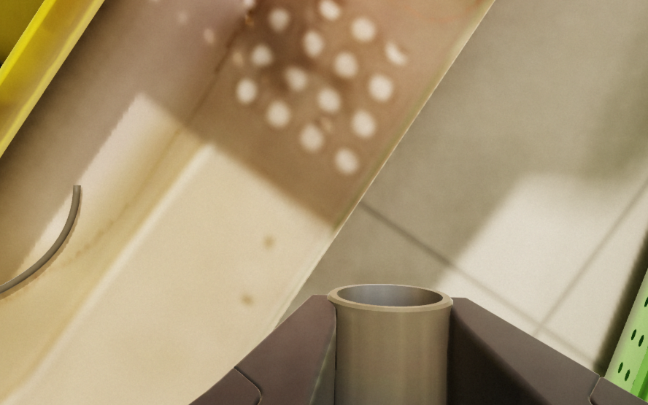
The actual distance between pixel x=347, y=206 and pixel x=380, y=149 is close to 21 millimeters.
In terms of distance to the camera, between pixel x=333, y=333 and pixel x=139, y=348 the larger belongs to pixel x=139, y=348.
In this image, the depth of pixel x=380, y=149 is roughly 198 millimeters.
The range from the camera to pixel x=445, y=8 is 195 millimeters.
The Euclidean distance from pixel x=476, y=6 to pixel x=216, y=81 measures 86 millimeters.
The direct distance between pixel x=445, y=8 and pixel x=333, y=333 works out to 136 millimeters.
